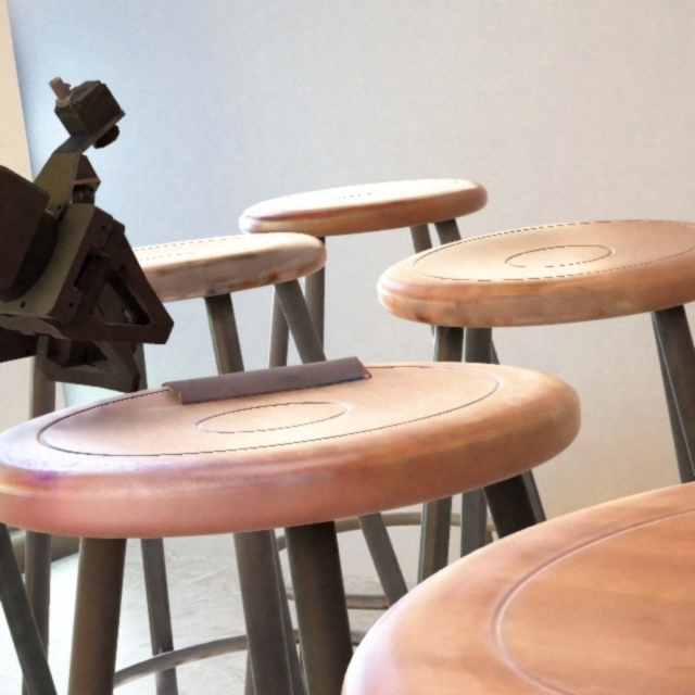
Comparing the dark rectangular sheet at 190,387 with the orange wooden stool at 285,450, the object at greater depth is the dark rectangular sheet.
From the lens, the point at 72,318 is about 94 cm away.
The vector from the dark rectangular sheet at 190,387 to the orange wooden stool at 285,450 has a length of 23 cm.
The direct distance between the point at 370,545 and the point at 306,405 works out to 88 cm.
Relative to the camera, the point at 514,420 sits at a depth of 86 cm.
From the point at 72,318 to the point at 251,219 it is 118 cm.
